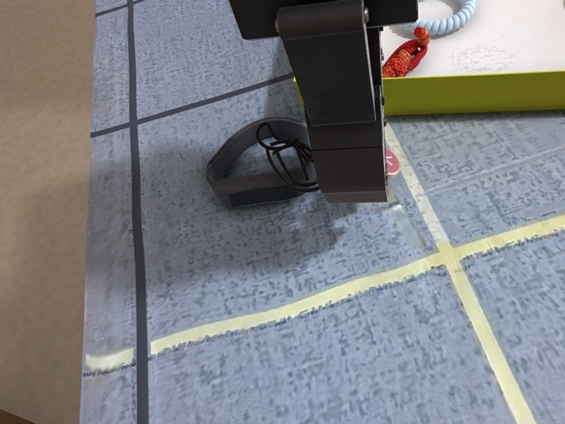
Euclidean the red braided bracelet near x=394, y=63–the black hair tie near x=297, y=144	4.3 in
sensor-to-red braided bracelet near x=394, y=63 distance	12.7 in
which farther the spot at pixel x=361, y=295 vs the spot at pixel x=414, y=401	the spot at pixel x=361, y=295
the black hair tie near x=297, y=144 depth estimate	10.2 in
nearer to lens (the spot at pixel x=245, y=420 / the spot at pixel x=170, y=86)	the spot at pixel x=245, y=420
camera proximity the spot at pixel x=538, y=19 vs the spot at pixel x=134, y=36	the spot at pixel x=538, y=19
